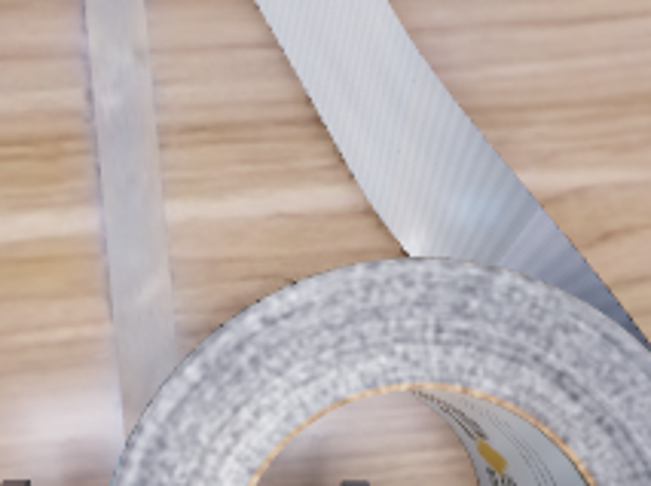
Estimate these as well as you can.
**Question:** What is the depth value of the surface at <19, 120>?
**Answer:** Close to 139 millimeters.

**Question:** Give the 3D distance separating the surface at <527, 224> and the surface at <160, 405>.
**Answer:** About 100 millimeters apart.

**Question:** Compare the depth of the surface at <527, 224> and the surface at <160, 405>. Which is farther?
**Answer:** The surface at <527, 224> is further away.

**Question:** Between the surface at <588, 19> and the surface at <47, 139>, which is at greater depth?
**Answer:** The surface at <588, 19>, by depth.

